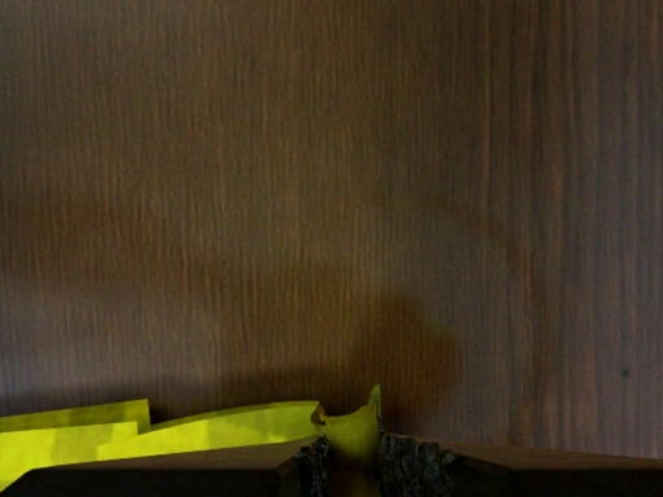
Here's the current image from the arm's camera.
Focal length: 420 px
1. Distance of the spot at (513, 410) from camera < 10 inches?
yes
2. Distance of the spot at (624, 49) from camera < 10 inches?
yes
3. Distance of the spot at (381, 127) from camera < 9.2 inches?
yes
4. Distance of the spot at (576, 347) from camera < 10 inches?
yes
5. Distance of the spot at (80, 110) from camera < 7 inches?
yes
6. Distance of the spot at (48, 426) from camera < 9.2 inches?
yes
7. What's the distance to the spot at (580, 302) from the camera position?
4.7 inches
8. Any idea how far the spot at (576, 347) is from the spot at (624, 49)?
3.4 inches
